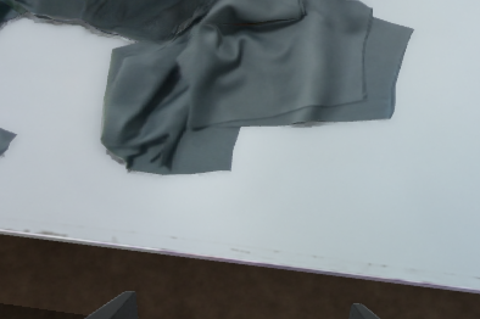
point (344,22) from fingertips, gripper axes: right 8.8 centimeters, up 7.3 centimeters, forward 30.7 centimeters
